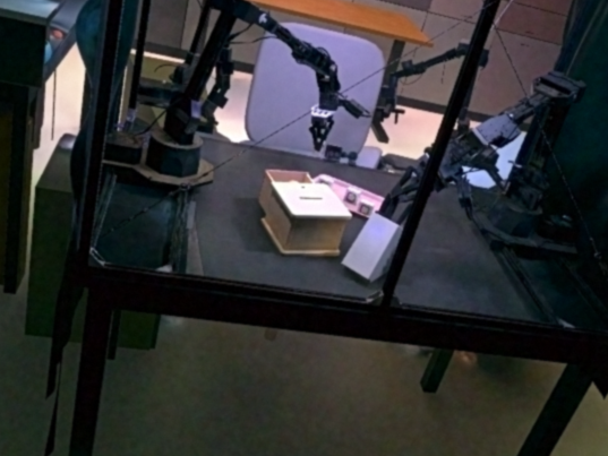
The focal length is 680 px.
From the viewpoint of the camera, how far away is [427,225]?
1836 millimetres

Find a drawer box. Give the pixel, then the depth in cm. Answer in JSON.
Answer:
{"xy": [285, 222], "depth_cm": 150.9}

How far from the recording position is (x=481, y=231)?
1.84 metres

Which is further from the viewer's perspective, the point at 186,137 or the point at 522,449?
the point at 522,449

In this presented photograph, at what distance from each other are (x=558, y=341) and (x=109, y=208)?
1.05 m

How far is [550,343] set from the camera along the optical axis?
4.949 ft

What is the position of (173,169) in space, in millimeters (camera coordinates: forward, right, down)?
(1611, -309, -140)

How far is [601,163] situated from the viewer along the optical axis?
1.85 m

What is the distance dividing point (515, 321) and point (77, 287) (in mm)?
1187

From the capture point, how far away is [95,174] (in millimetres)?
1193

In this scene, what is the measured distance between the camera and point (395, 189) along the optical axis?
4.889 feet

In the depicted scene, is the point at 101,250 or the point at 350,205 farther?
the point at 350,205

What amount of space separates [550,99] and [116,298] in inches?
42.17

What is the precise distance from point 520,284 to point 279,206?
64.1 cm

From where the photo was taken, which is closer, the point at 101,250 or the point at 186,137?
the point at 101,250

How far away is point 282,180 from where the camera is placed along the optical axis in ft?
5.52

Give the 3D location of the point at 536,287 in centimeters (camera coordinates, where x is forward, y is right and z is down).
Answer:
(164.8, 57.0, 14.7)

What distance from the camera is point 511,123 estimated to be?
1504 millimetres
